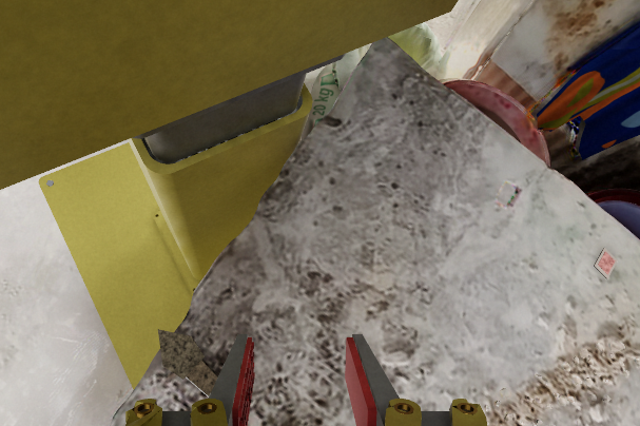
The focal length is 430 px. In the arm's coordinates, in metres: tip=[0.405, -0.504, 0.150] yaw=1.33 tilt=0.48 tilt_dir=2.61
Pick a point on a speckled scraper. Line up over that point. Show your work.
Speckled scraper: at (176, 361)
Going straight down, the gripper lands at: (269, 353)
Offset right in the image ≈ -0.070 m
Offset up in the image ≈ -0.005 m
Image right, in the arm's axes = (cos(yaw), sin(yaw)) = (cos(1.33), sin(1.33)) = (0.238, 0.971)
Image up, in the arm's axes = (-sin(yaw), cos(yaw)) = (-0.971, 0.238)
Move = offset right × image right + offset up × image up = -0.070 × (0.238, 0.971) + (-0.005) × (-0.971, 0.238) = (-0.012, -0.069) m
Goal = tip + move = (0.405, -0.504) + (-0.012, -0.069) = (0.393, -0.573) m
Distance to move = √((-0.012)² + (-0.069)²) = 0.070 m
Lined up already (within 0.02 m)? 0.070 ≥ 0.02, so no
